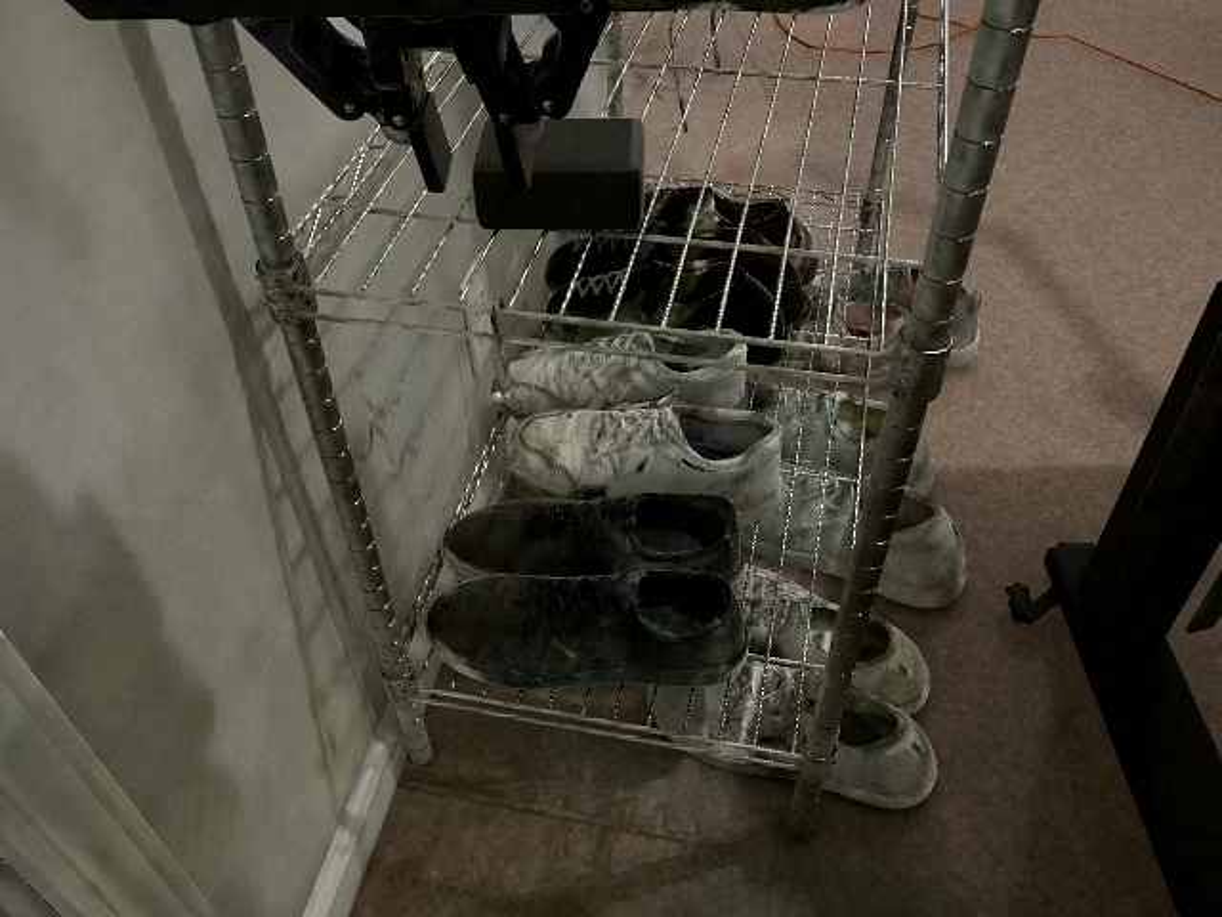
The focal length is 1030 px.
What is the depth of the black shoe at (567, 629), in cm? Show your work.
Actual span ~ 28.3 cm
Edges: (426, 631), (748, 627)
Span in pixels = sqrt((748 - 426)**2 + (631 - 627)**2) = 322 px
Distance from the camera = focal length * actual span / span in pixels = 1030 * 28.3 / 322 = 90.5 cm
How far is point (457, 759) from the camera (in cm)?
102.6
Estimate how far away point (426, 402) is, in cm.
100.6
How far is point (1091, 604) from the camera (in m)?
1.042
